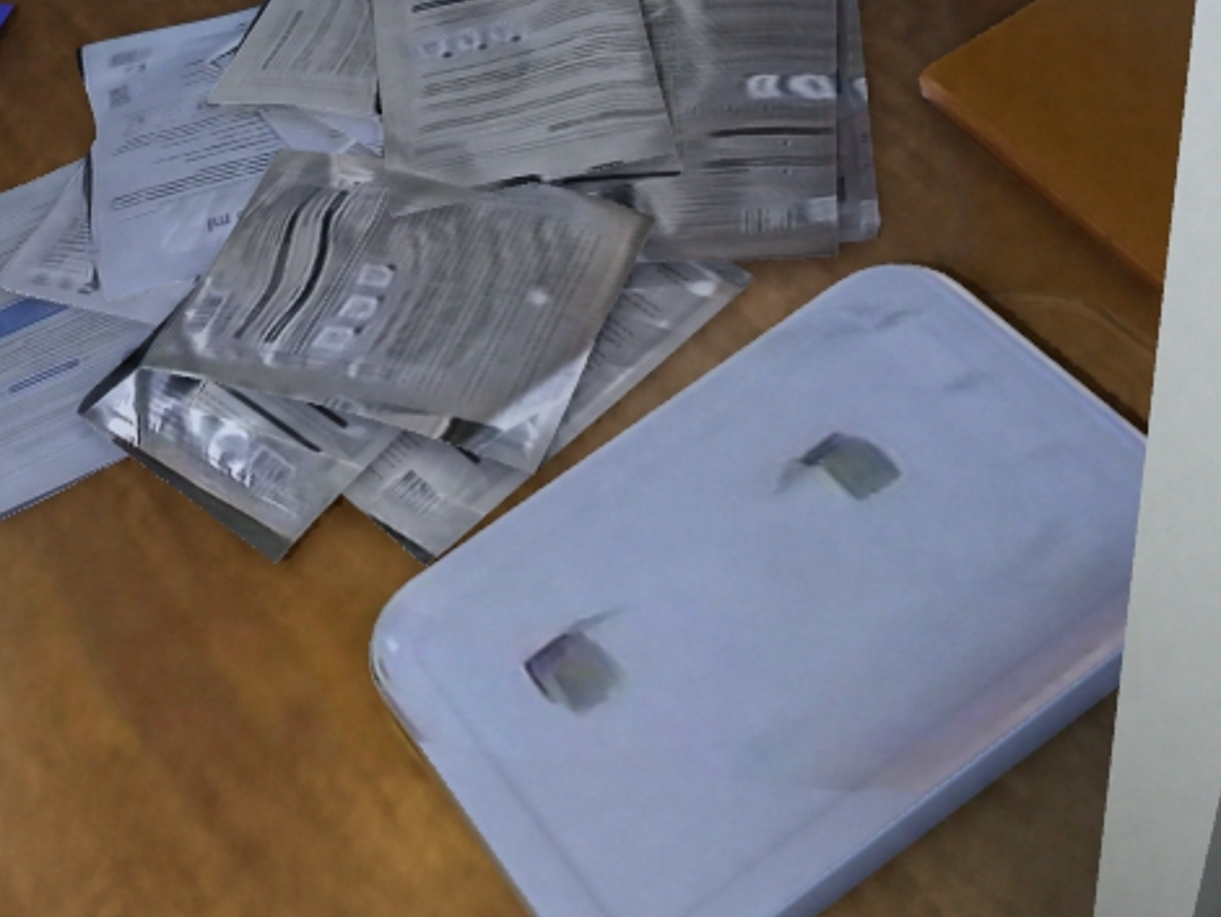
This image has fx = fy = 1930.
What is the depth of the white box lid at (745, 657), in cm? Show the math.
Physical span: about 25.3 cm
Edge pixels: (480, 844), (1106, 405)
Span in the image = sqrt((1106 - 480)^2 + (844 - 405)^2) = 765 px
Depth = focal length * physical span / span in the image = 1930 * 25.3 / 765 = 63.8 cm
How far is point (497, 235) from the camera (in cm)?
74.1
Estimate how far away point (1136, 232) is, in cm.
69.4
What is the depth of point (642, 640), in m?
0.634
